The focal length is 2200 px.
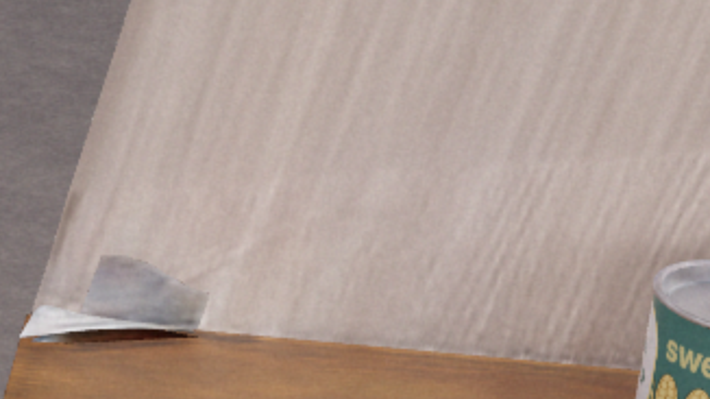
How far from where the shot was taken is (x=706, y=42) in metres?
0.82

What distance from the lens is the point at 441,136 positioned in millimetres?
833

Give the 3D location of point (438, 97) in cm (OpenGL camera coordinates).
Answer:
(3.1, 3.8, -82.7)

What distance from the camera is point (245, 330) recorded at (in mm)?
861

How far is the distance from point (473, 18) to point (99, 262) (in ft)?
0.57

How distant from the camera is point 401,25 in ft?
2.68

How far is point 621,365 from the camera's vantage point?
0.87 m

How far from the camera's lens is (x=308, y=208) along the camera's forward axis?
0.84 meters

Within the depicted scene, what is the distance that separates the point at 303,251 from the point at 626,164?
0.13m

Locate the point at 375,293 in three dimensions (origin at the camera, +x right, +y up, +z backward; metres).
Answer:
(0.008, -0.036, -0.857)

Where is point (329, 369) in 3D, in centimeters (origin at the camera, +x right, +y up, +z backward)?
(-1.0, -6.5, -84.1)

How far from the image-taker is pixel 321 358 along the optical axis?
2.786 feet

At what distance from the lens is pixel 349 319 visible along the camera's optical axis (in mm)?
861

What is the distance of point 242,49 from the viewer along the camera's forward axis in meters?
0.82

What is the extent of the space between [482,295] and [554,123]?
0.246ft
